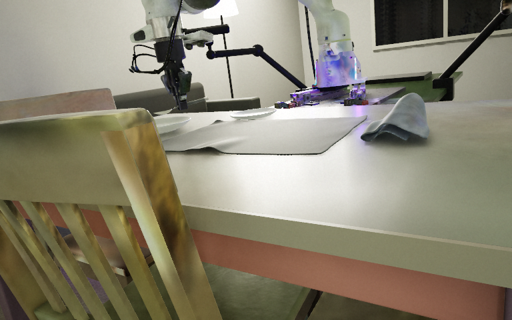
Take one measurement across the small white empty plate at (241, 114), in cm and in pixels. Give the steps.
Actual span ~ 13.0 cm
Opposite edges: (230, 116), (275, 111)
Apparent span = sqrt((275 - 230)**2 + (116 - 111)**2) = 45 px
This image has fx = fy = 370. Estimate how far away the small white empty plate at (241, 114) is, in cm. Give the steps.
Depth = focal length * actual span / apparent span = 370 * 13.0 / 45 = 106.9 cm
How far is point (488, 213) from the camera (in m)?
0.333
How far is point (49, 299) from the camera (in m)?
0.619
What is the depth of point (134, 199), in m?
0.365
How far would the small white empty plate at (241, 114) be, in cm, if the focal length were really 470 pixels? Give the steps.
Depth = focal length * actual span / apparent span = 470 * 13.0 / 45 = 135.8 cm
